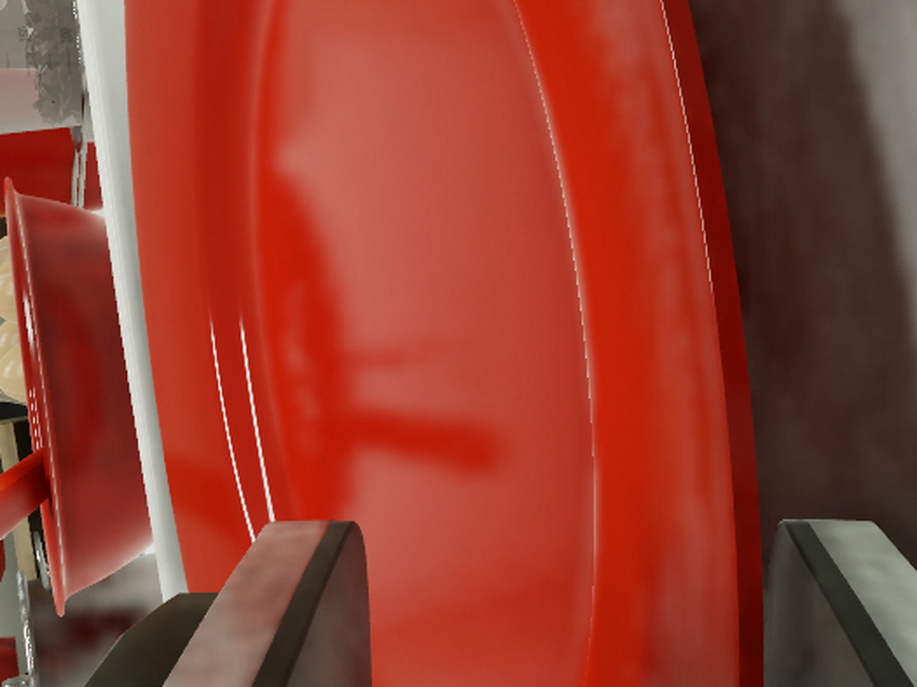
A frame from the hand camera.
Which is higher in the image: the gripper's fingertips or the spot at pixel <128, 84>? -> The spot at pixel <128, 84>.
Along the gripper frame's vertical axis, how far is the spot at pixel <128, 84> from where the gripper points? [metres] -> Up: 0.044 m.
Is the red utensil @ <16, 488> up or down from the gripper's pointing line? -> Down.
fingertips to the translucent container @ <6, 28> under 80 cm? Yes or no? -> Yes.
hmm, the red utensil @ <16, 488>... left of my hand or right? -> Left.
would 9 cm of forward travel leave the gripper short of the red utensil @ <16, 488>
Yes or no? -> Yes.
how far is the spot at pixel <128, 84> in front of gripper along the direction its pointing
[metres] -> 0.202 m.
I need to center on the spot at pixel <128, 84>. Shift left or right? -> Left.
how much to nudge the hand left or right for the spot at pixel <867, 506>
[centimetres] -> Right: 2.6 cm.
